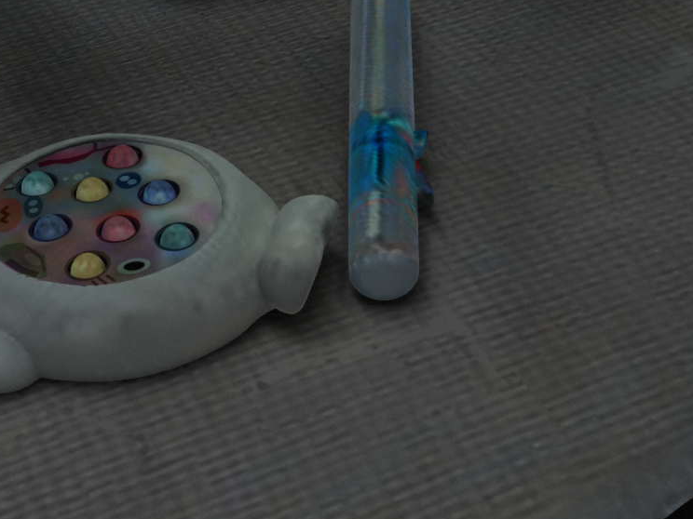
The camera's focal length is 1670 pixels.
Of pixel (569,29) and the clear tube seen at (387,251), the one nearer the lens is the clear tube seen at (387,251).
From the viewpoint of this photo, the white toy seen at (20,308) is 925 mm away.
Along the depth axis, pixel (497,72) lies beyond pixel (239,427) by 261 mm.
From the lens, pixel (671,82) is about 1150 mm away.
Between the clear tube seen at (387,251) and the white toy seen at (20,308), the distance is 210 mm.
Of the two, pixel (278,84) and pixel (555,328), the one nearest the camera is pixel (555,328).
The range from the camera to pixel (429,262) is 1009 mm.
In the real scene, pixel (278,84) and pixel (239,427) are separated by 337 mm, point to point.
